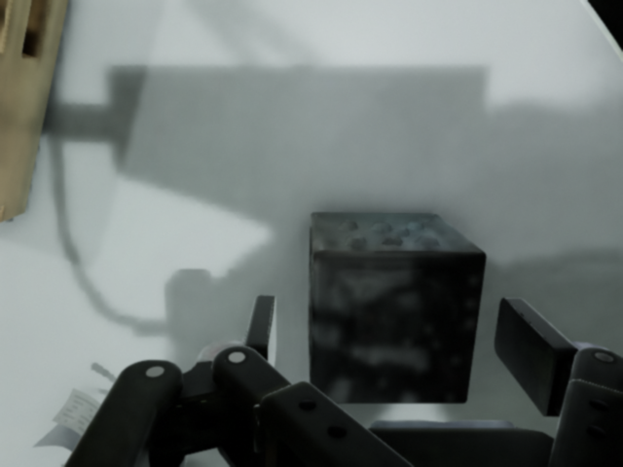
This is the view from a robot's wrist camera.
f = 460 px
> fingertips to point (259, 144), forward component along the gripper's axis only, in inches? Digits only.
1.3
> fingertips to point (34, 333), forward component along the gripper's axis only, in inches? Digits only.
1.3
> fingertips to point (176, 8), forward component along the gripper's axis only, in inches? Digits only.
1.3
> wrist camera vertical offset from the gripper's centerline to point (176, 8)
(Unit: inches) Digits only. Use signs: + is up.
4.2
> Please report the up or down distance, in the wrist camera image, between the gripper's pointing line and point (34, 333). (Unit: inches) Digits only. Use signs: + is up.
-1.0
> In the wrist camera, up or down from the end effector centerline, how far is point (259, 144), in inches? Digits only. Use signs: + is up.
2.3
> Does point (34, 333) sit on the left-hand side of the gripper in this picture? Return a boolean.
true
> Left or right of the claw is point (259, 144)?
left
